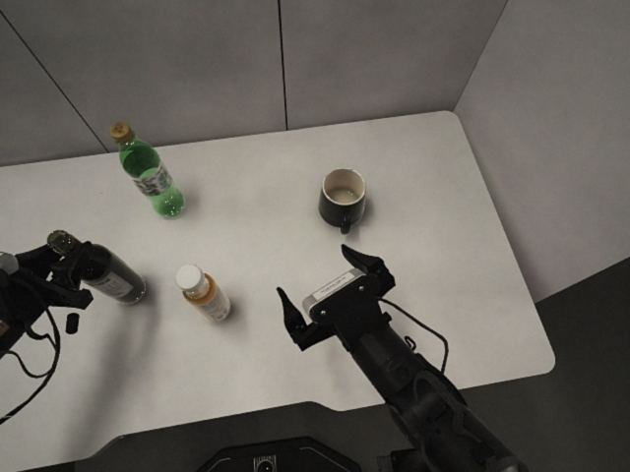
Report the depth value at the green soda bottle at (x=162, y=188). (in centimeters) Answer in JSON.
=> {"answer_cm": 70.4}
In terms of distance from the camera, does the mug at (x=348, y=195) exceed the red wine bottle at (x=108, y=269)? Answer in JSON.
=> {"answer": true}
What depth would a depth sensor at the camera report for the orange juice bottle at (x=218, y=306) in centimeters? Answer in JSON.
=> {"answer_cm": 64.7}
